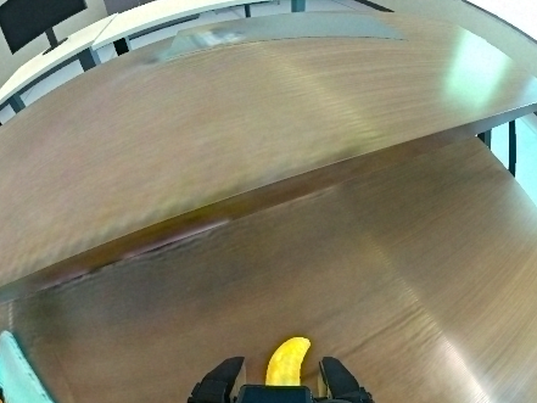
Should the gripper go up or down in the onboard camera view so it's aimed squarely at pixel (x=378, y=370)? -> down
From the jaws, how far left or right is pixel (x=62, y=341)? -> left 0.223 m
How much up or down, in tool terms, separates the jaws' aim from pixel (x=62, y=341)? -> down 0.027 m
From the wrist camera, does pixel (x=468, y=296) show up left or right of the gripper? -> right
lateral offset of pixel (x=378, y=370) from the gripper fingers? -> right 0.074 m
